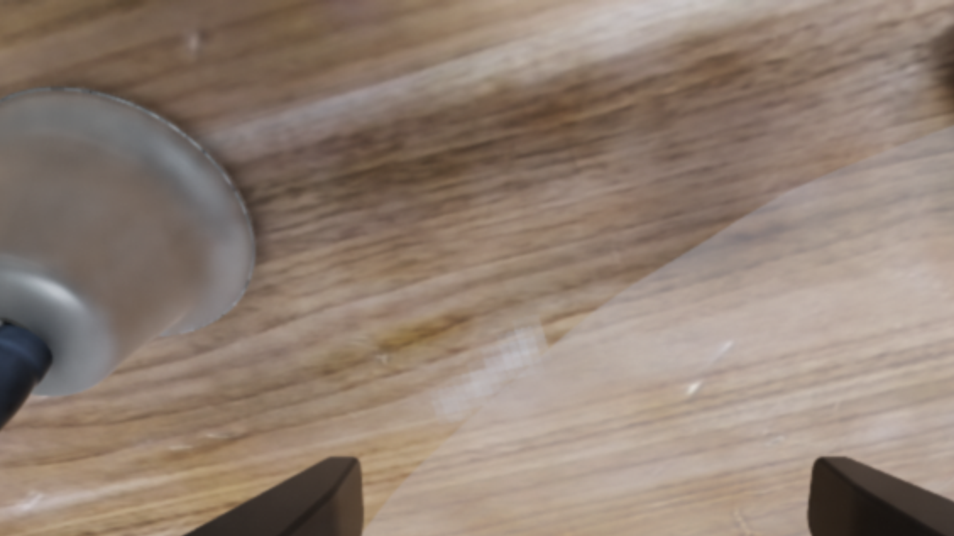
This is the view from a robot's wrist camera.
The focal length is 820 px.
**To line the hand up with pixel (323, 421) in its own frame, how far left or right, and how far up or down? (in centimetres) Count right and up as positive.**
-7.2, -5.3

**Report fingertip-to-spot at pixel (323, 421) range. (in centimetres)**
16.9

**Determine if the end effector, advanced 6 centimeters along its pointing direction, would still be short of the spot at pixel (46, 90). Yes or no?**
yes

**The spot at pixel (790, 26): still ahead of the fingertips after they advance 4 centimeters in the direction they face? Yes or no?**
yes

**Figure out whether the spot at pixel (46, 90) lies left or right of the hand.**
left

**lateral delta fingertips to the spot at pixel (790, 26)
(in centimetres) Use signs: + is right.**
5.1

